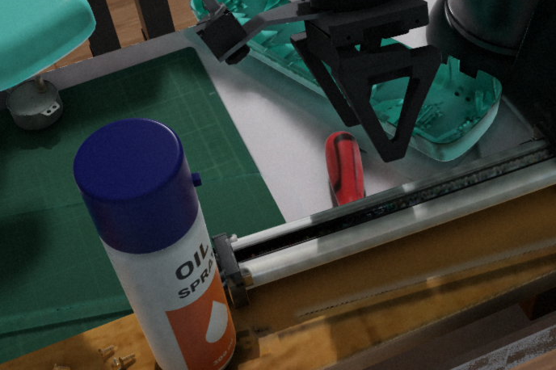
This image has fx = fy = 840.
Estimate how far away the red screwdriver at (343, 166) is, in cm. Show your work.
Actual size ≈ 3.1 cm
Opposite edges: (327, 170), (362, 163)
Apparent size = sqrt((362 - 327)^2 + (170 - 163)^2) = 36 px
Distance = focal length * actual size / apparent size = 840 * 3.1 / 36 = 72.3 cm
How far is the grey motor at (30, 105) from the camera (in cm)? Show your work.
Actual size ≈ 4.8 cm
Opposite edges: (11, 115), (58, 93)
Apparent size = sqrt((58 - 11)^2 + (115 - 93)^2) = 52 px
Distance = focal length * actual size / apparent size = 840 * 4.8 / 52 = 77.5 cm
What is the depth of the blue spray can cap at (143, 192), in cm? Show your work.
Actual size ≈ 7.1 cm
Opposite edges: (112, 122), (167, 247)
Apparent size = sqrt((167 - 112)^2 + (247 - 122)^2) = 137 px
Distance = focal length * actual size / apparent size = 840 * 7.1 / 137 = 43.5 cm
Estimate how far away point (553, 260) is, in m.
0.604
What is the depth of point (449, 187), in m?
0.623
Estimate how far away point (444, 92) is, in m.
0.804
